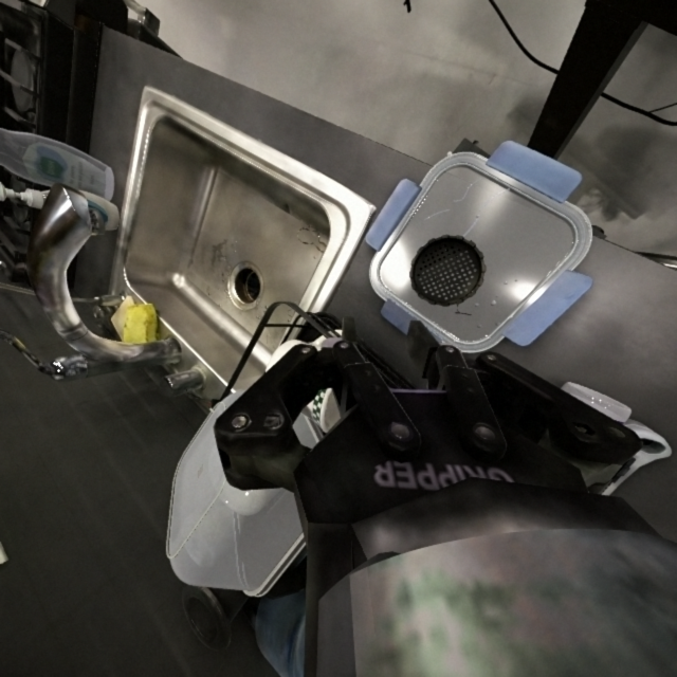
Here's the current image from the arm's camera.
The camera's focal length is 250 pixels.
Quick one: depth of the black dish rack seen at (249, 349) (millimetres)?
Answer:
274 mm
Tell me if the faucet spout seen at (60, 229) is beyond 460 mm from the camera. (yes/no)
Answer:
No
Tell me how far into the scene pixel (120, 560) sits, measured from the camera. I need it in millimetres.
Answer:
337 mm
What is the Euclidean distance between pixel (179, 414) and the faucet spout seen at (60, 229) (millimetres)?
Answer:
406 mm
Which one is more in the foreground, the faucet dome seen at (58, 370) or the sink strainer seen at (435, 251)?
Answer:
The sink strainer
